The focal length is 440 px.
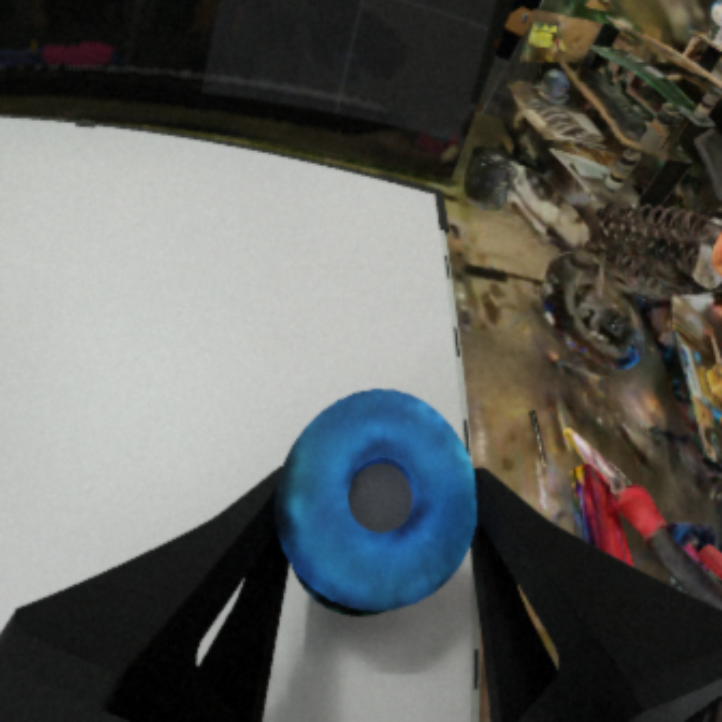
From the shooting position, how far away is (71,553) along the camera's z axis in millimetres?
118

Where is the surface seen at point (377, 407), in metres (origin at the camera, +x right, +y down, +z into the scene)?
(0.004, 0.011, 0.105)

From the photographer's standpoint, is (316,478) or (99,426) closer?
(316,478)

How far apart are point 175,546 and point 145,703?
2.9 cm

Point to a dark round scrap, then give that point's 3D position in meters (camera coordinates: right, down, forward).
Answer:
(574, 295), at (0.153, -0.043, 0.285)

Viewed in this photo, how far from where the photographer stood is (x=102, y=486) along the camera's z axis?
13.2 cm

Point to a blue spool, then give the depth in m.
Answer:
[383, 518], 0.097 m

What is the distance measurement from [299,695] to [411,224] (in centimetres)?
22.8

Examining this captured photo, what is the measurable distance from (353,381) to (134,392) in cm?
8.7

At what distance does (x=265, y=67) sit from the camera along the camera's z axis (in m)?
0.26

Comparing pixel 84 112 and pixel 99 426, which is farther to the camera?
pixel 84 112

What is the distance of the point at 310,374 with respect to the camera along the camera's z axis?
6.90 inches

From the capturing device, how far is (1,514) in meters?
0.11

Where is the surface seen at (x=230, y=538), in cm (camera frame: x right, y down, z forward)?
(-2.1, 3.0, 6.8)

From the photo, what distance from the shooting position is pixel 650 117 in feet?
0.81

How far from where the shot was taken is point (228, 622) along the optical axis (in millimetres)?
83

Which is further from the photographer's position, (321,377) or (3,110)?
(3,110)

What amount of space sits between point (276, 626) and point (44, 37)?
41.2 cm

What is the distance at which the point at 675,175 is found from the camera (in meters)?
0.24
